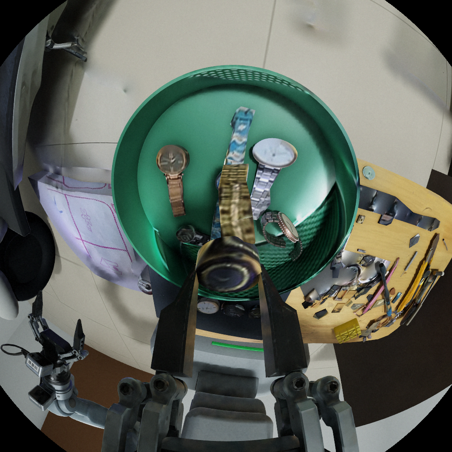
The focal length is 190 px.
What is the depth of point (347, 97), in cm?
32.4
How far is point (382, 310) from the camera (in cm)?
30.3
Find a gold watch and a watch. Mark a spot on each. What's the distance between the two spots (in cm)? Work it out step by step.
Gold watch: pixel (220, 258), depth ~ 8.8 cm
Watch: pixel (173, 167), depth ~ 19.9 cm
Offset in the image plane ~ 9.7 cm
Depth offset = 19.9 - 8.8 = 11.1 cm
Distance = sqrt(offset in the image plane**2 + depth offset**2) = sqrt(9.7**2 + 11.1**2) = 14.7 cm
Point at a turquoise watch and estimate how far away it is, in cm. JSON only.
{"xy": [241, 120], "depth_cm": 17.6}
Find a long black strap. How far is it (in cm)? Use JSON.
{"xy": [389, 209], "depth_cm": 19.9}
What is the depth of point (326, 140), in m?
0.17
